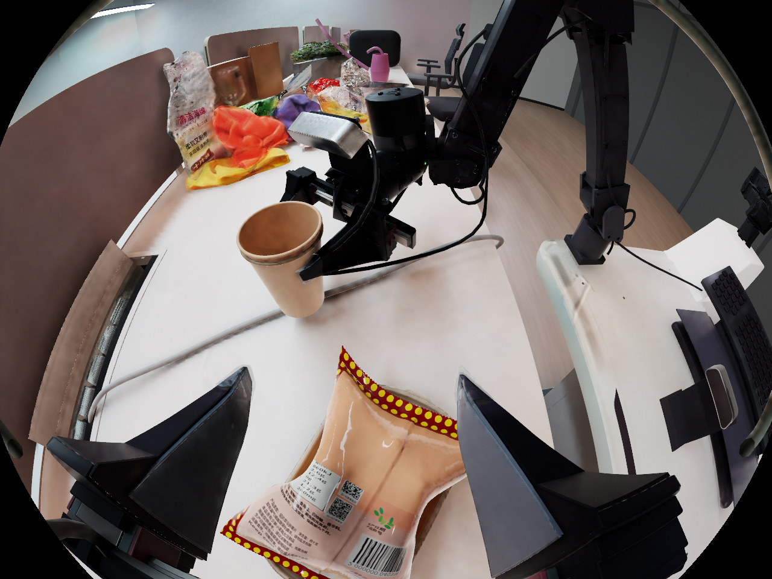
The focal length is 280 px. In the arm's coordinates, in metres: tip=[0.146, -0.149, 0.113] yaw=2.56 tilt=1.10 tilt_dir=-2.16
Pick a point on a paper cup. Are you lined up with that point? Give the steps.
Paper cup: pixel (260, 236)
Spot straight below the gripper: (360, 420)
Gap right in the picture ~ -0.105 m
Gap up in the picture ~ 0.161 m
Picture right, in the arm's axes = (cos(yaw), sin(yaw)) = (cos(2.56), sin(2.56)) = (-0.836, 0.549)
Picture up, in the arm's axes = (-sin(yaw), cos(yaw)) = (-0.549, -0.836)
Move = gap right * picture right + gap up * picture up = -0.105 * (-0.836, 0.549) + 0.161 * (-0.549, -0.836) = (-0.001, -0.192) m
Goal = tip + move = (0.146, -0.149) + (-0.001, -0.192) = (0.145, -0.341) m
Distance to move = sqrt((-0.001)**2 + (-0.192)**2) = 0.192 m
Lined up (within 0.02 m)? 0.192 >= 0.02, so no
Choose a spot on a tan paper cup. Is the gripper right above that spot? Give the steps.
Tan paper cup: pixel (283, 271)
Spot straight below the gripper: (360, 420)
Gap right in the picture ~ -0.067 m
Gap up in the picture ~ 0.111 m
Picture right, in the arm's axes = (cos(yaw), sin(yaw)) = (cos(2.56), sin(2.56)) = (-0.836, 0.549)
Picture up, in the arm's axes = (-sin(yaw), cos(yaw)) = (-0.549, -0.836)
Move = gap right * picture right + gap up * picture up = -0.067 * (-0.836, 0.549) + 0.111 * (-0.549, -0.836) = (-0.005, -0.130) m
Goal = tip + move = (0.146, -0.149) + (-0.005, -0.130) = (0.141, -0.279) m
Distance to move = sqrt((-0.005)**2 + (-0.130)**2) = 0.130 m
Lined up (within 0.02 m)? 0.130 >= 0.02, so no
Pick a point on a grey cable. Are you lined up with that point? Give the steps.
Grey cable: pixel (227, 333)
Spot straight below the gripper: (360, 420)
Gap right in the picture ~ -0.167 m
Gap up in the picture ~ 0.107 m
Picture right, in the arm's axes = (cos(yaw), sin(yaw)) = (cos(2.56), sin(2.56)) = (-0.836, 0.549)
Picture up, in the arm's axes = (-sin(yaw), cos(yaw)) = (-0.549, -0.836)
Move = gap right * picture right + gap up * picture up = -0.167 * (-0.836, 0.549) + 0.107 * (-0.549, -0.836) = (0.081, -0.181) m
Goal = tip + move = (0.146, -0.149) + (0.081, -0.181) = (0.227, -0.330) m
Distance to move = sqrt(0.081**2 + (-0.181)**2) = 0.198 m
Lined up (within 0.02 m)? 0.198 >= 0.02, so no
